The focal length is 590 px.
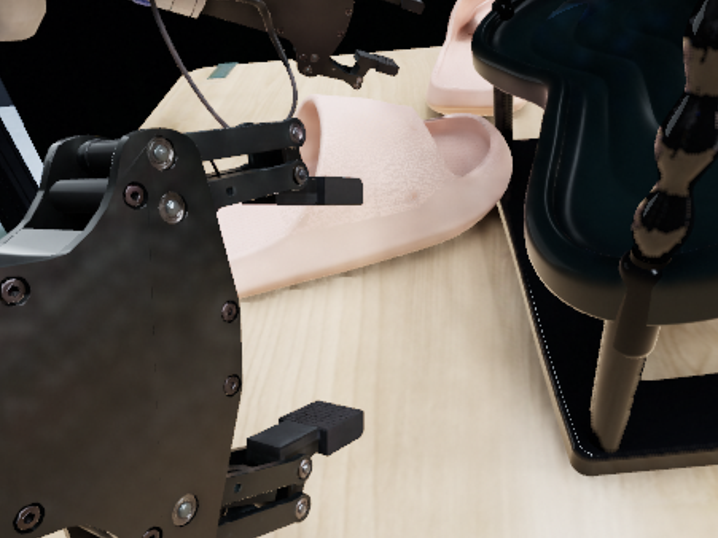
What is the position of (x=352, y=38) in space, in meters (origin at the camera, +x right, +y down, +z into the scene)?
(-0.015, -0.612, 1.559)

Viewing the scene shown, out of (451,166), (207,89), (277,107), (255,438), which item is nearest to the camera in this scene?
(255,438)

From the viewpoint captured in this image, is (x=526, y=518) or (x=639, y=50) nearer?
(x=526, y=518)

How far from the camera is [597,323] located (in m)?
0.278

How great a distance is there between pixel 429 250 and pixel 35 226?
0.261 meters

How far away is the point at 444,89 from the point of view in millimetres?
478

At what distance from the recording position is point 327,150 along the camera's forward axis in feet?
1.048

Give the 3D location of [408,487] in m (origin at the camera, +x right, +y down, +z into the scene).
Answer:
(0.020, 0.088, 0.236)

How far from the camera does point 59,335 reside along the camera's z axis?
0.320 ft

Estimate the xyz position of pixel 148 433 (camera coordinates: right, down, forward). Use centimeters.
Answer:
(-3.9, 3.1, 11.2)

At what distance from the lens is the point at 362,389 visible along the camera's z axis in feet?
0.915

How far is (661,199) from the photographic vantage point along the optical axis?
0.494ft

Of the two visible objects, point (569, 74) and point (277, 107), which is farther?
point (277, 107)

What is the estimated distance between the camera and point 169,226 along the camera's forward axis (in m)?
0.113

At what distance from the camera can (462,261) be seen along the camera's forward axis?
1.124ft

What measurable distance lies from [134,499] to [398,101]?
1.556 ft

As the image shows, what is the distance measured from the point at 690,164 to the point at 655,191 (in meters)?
0.015

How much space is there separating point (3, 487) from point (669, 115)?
0.155 meters

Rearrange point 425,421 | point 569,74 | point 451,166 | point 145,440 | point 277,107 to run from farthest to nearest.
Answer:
point 277,107, point 451,166, point 569,74, point 425,421, point 145,440

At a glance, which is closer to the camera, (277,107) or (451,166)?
(451,166)

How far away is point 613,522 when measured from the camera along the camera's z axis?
213 millimetres

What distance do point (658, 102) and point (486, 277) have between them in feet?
0.436

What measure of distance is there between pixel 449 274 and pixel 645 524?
0.163 metres
